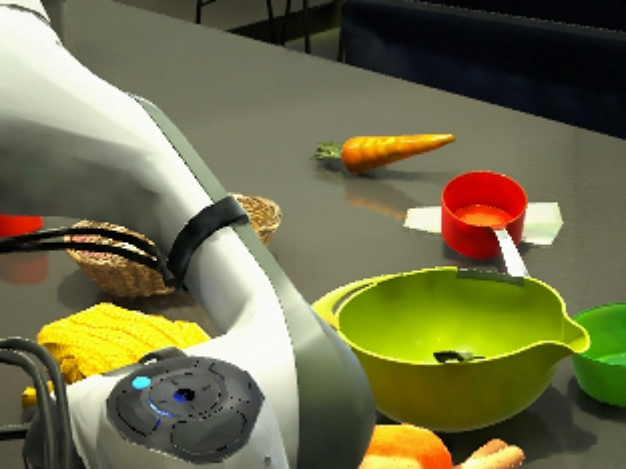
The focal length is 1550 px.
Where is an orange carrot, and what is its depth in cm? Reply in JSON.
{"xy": [372, 147], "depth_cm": 181.3}
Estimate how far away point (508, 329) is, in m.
1.34
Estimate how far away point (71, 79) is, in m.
0.85
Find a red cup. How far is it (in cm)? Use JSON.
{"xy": [470, 227], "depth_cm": 155.1}
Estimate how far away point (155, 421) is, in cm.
67.3
